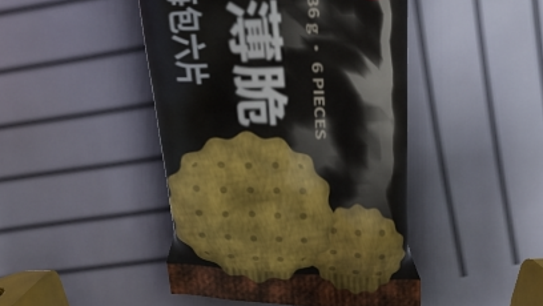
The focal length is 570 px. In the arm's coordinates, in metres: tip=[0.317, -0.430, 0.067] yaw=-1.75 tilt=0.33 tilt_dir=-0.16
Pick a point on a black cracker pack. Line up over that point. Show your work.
Black cracker pack: at (308, 154)
Where the gripper would land: (284, 229)
Offset right in the image ≈ 0.005 m
Offset up in the image ≈ 0.016 m
Image right, in the arm's axes = (cos(yaw), sin(yaw)) = (cos(-1.75), sin(-1.75)) = (-0.178, -0.984)
Image up, in the arm's axes = (-sin(yaw), cos(yaw)) = (0.984, -0.178)
Move = offset right * image right + offset up * image up = 0.005 * (-0.178, -0.984) + 0.016 * (0.984, -0.178) = (0.015, -0.008) m
New position = tip + move = (0.317, -0.430) + (0.015, -0.008) = (0.332, -0.438) m
Distance to move = sqrt(0.015^2 + (-0.008)^2) = 0.017 m
Lined up already (within 0.02 m)? 0.017 < 0.02, so yes
